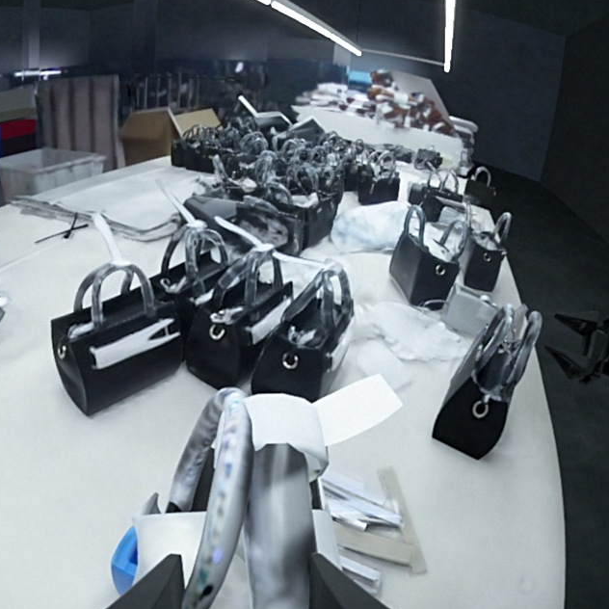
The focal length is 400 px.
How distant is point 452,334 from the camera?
2.951 feet

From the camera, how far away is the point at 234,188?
1213 millimetres

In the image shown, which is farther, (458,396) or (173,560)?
(458,396)

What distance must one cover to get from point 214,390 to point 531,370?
2.387ft

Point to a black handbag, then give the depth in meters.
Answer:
(143,334), 0.550 meters

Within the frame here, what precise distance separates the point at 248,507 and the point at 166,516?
71 millimetres

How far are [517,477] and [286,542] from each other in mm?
665

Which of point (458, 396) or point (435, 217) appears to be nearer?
point (458, 396)

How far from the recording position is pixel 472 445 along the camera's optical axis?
23.27 inches

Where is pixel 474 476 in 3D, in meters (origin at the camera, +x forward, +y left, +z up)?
(0.568, -0.285, -0.275)

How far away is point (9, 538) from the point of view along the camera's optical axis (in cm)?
33.3

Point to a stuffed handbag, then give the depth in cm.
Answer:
[412, 263], 100.8 cm

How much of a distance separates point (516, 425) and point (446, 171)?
52.64 inches

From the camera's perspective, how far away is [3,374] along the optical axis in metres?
0.56

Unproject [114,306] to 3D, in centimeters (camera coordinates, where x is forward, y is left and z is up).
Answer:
(57.6, 30.0, -0.5)

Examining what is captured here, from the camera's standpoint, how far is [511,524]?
0.49 metres

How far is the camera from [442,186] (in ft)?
5.47

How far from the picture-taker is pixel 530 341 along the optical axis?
54.1 centimetres

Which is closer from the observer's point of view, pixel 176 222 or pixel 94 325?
pixel 94 325
